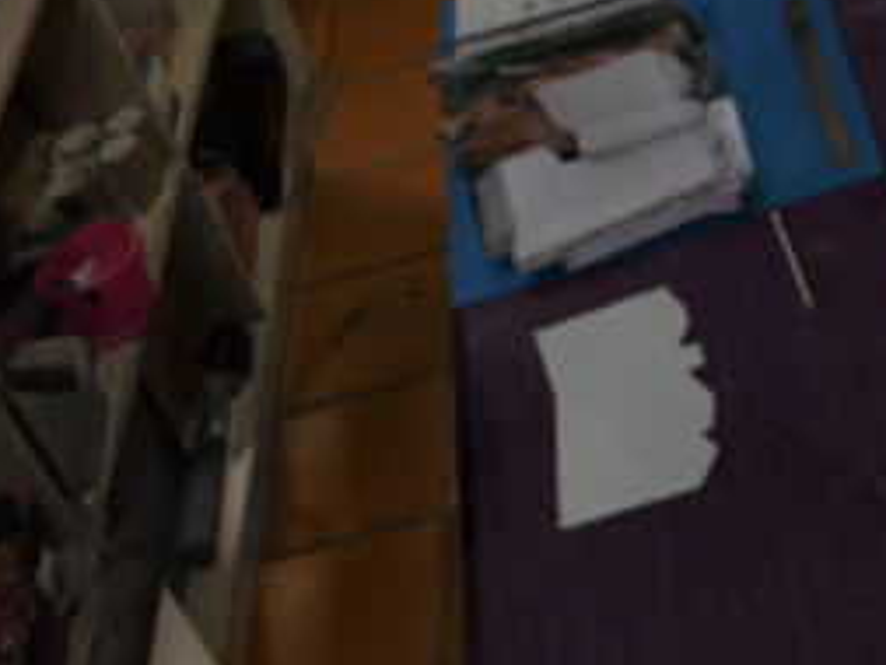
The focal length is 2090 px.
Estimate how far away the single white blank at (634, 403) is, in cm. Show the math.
Actual size: about 13.6 cm
Endpoints: (556, 422), (703, 388)
Apparent size = sqrt((703 - 556)^2 + (422 - 388)^2) = 151 px
Distance from the camera = focal length * actual size / apparent size = 2090 * 13.6 / 151 = 188.2 cm
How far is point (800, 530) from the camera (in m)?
1.677
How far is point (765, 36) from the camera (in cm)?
227.7
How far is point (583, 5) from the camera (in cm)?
230.4
